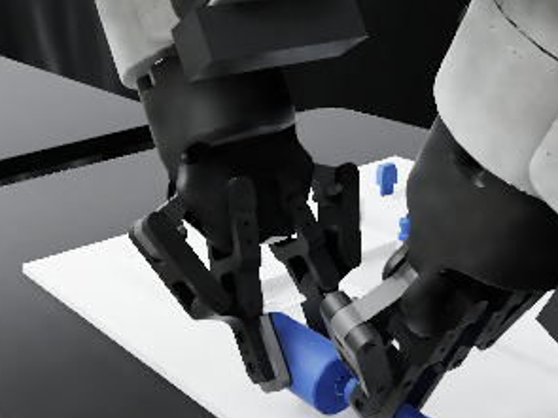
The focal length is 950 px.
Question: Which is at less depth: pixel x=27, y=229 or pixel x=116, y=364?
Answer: pixel x=116, y=364

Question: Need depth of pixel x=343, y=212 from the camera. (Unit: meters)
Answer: 0.506

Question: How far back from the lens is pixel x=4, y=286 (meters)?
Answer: 0.676

